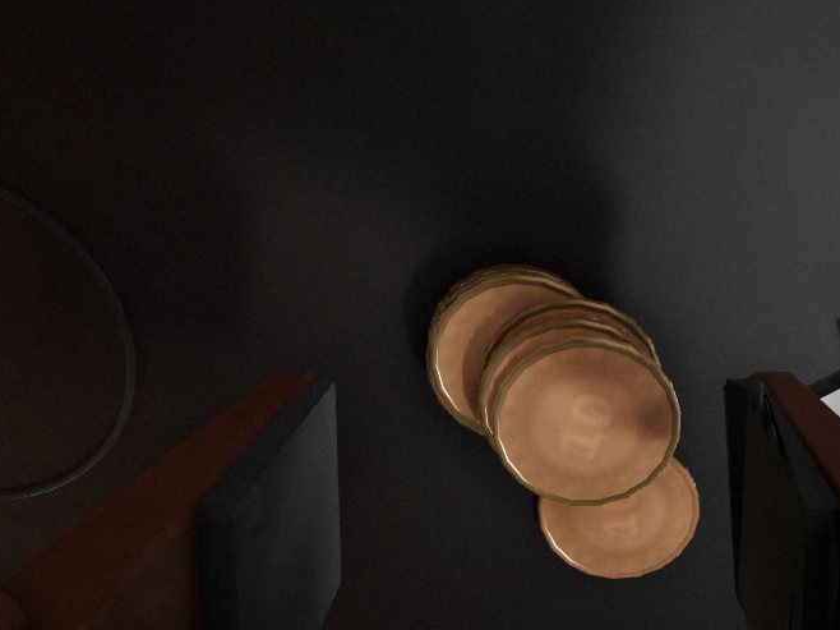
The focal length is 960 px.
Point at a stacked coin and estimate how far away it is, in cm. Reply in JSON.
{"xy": [564, 401], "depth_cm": 13.3}
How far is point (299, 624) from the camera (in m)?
0.097
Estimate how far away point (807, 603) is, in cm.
7.9
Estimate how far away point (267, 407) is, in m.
0.100
